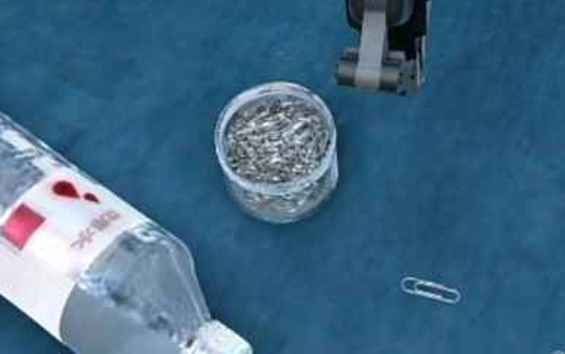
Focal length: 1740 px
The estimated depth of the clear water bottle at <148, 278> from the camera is 77.9 centimeters.
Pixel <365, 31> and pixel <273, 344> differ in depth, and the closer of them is pixel <365, 31>.
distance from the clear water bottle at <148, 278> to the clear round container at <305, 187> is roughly 9.6 centimeters
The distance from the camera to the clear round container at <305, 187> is 83.1 centimeters.
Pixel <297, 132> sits 85.5 centimeters from the camera.
